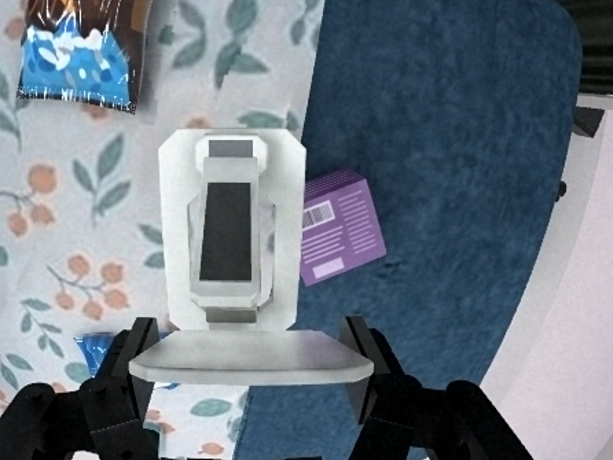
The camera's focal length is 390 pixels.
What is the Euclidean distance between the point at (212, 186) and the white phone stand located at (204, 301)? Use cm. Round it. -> ~5 centimetres
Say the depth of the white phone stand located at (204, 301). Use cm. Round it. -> ~12 centimetres
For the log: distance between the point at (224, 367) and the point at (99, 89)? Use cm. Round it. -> ~24 centimetres
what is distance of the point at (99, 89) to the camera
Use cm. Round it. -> ~24 centimetres
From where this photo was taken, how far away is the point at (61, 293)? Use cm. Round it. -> ~30 centimetres
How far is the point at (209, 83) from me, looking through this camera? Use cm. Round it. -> ~27 centimetres
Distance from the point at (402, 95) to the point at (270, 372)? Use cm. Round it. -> ~27 centimetres
